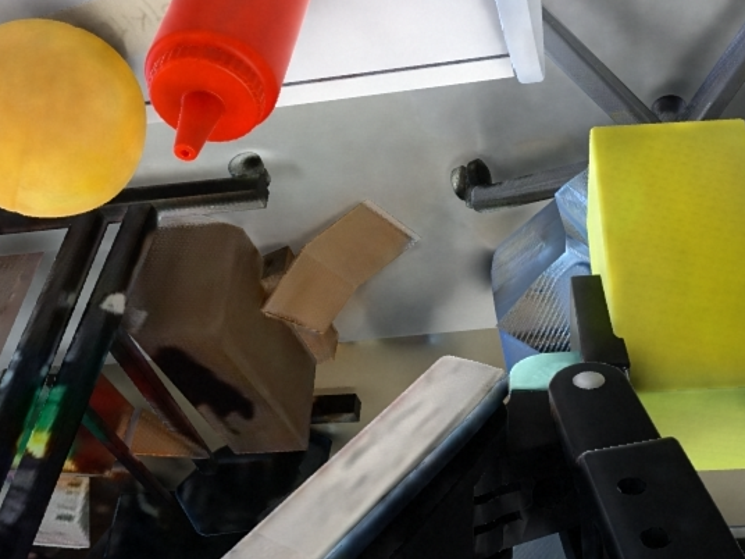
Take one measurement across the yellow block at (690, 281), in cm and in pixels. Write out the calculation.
Real size ≈ 6.6 cm
Edges: (649, 124), (741, 468)
Size in the image = √((741 - 649)² + (468 - 124)²) = 356 px
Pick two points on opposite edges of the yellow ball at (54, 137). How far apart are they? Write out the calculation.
Real size ≈ 6.6 cm
Edges: (54, 20), (54, 216)
Size in the image = 216 - 20 = 196 px
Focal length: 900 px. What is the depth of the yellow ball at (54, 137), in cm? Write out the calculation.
Distance from the camera = focal length × real size / size in the image = 900 × 6.6 / 196 = 30.3 cm
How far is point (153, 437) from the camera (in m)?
1.698
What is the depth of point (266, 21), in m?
0.241
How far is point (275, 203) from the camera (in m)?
1.596
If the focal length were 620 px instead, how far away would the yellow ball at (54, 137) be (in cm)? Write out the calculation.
Distance from the camera = focal length × real size / size in the image = 620 × 6.6 / 196 = 20.9 cm
